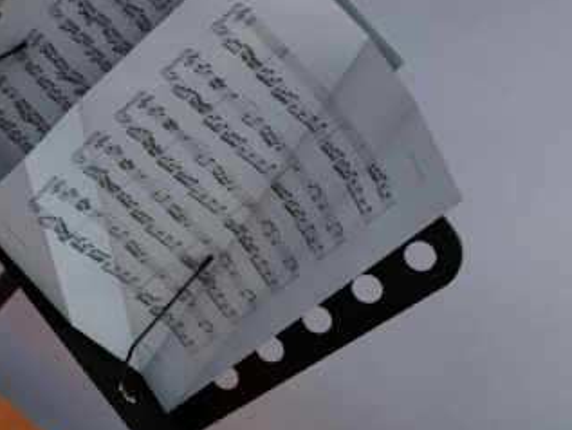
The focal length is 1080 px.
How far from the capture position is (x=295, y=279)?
2.328 feet

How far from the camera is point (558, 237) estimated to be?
44.04 inches

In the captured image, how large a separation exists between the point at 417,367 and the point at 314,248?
0.56 meters

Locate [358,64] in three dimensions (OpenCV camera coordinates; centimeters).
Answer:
(4.4, -9.2, 66.1)

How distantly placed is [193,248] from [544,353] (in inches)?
22.55

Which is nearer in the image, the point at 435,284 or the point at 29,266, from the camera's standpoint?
the point at 435,284

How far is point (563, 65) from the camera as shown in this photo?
40.85 inches

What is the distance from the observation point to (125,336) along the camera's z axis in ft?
2.56

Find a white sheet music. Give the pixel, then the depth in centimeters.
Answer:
(154, 163), 71.2 centimeters

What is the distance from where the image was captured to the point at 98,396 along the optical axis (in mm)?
1314

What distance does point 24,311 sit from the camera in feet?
4.18

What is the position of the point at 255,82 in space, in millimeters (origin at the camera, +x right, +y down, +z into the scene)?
(-19, -83, 676)

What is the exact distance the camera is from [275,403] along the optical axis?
127.3cm

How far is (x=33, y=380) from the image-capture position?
4.329 feet

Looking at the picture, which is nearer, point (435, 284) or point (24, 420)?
point (435, 284)

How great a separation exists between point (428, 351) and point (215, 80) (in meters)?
0.61

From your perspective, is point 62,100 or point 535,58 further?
point 535,58

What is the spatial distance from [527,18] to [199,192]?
0.45 metres
